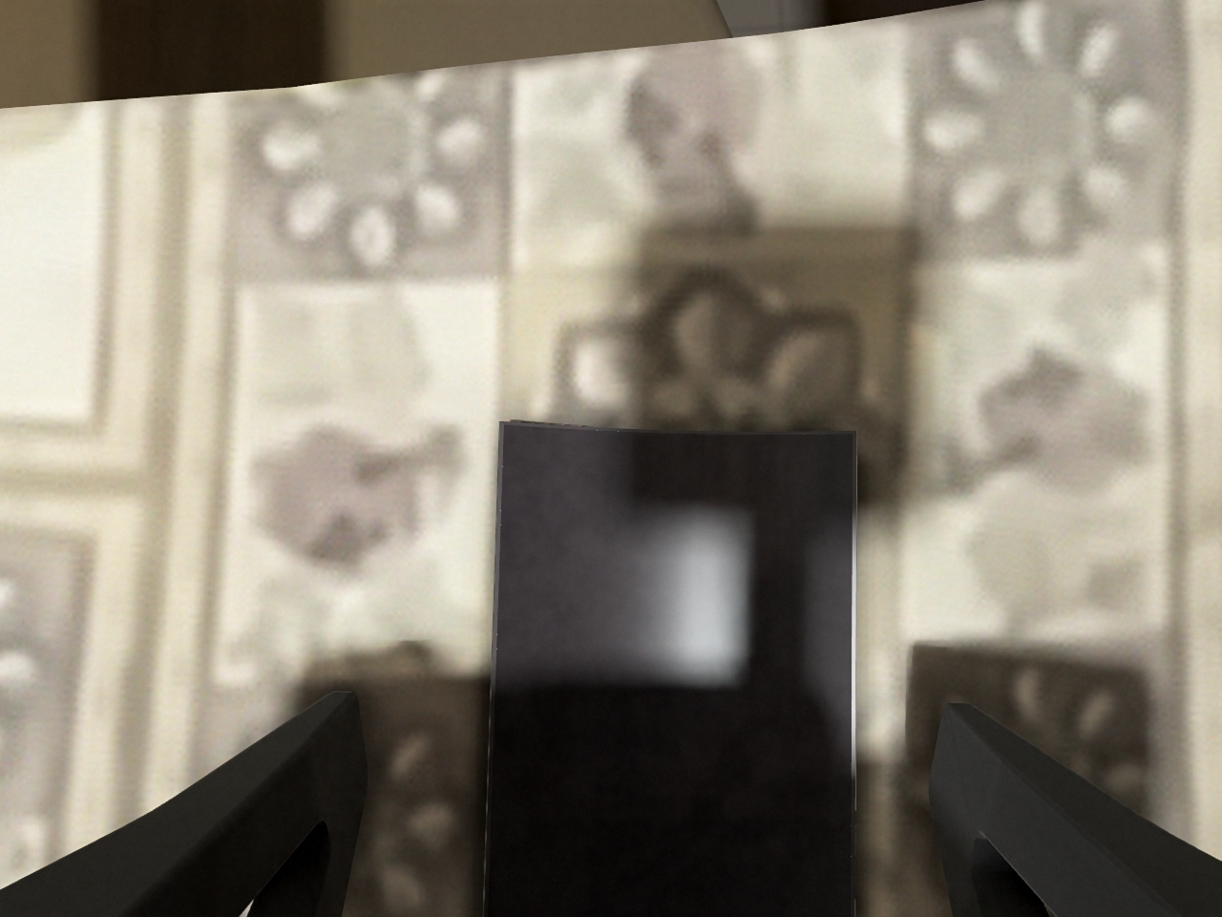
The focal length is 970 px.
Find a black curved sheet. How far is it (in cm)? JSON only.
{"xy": [674, 585], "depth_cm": 13.6}
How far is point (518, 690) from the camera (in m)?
0.131
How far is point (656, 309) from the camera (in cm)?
14.1
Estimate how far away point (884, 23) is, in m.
0.143
